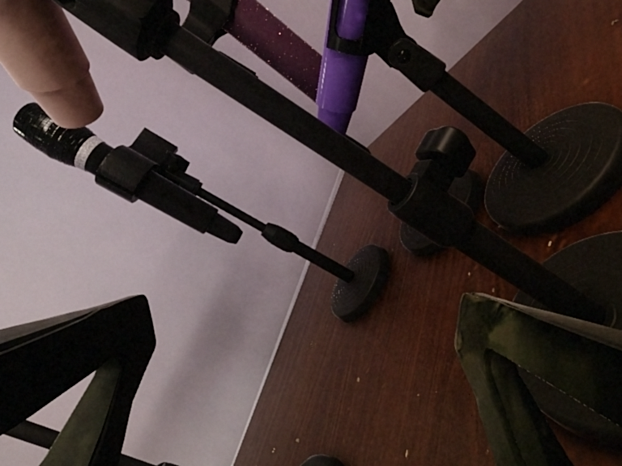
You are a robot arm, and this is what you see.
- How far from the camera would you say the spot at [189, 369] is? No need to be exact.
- About 61 centimeters
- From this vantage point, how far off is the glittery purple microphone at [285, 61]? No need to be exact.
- About 33 centimeters
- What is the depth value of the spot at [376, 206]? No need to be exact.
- About 59 centimeters
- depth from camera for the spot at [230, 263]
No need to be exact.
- About 71 centimeters
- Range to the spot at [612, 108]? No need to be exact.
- About 25 centimeters
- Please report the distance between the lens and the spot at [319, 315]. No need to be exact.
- About 56 centimeters
